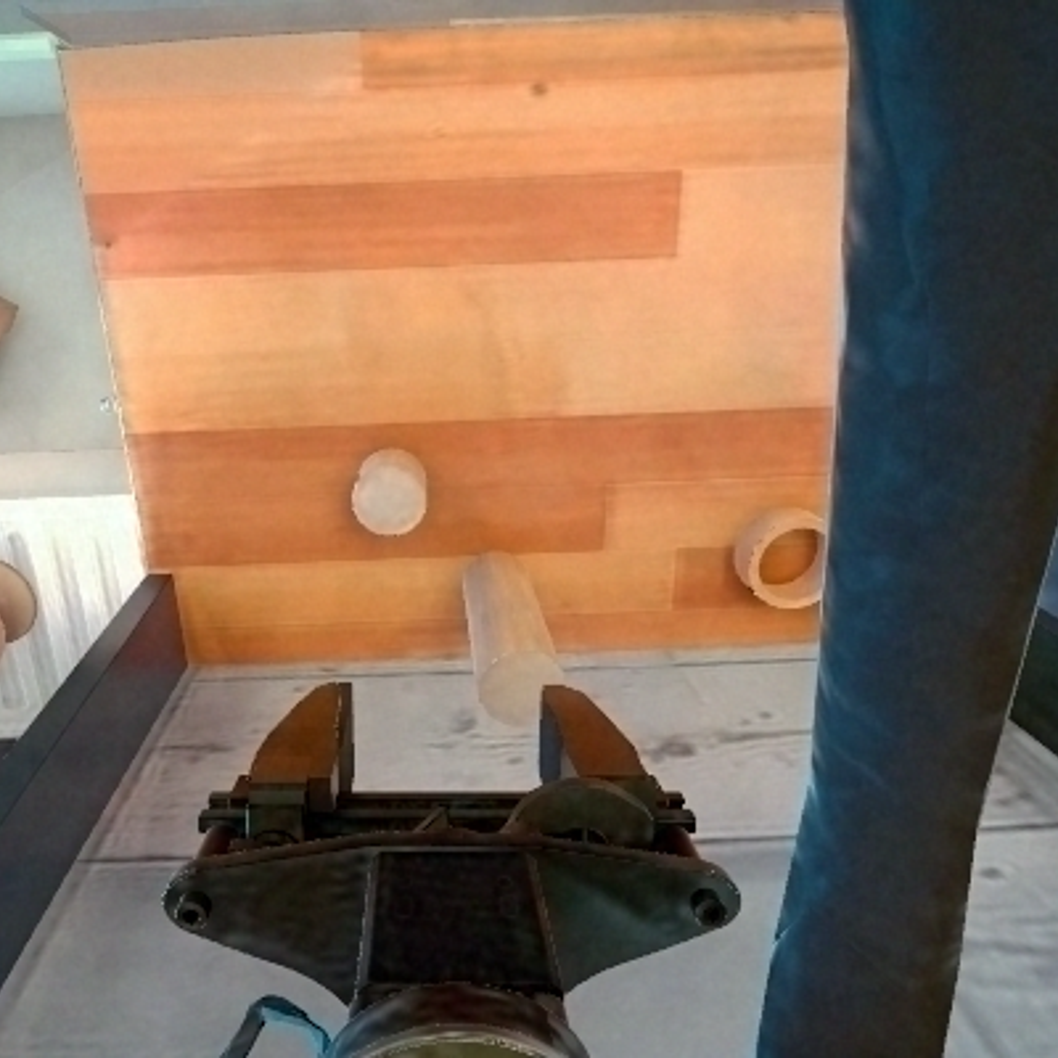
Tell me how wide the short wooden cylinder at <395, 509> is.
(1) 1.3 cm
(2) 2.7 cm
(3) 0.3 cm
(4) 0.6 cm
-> 2
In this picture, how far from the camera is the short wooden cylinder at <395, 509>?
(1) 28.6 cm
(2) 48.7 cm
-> 1
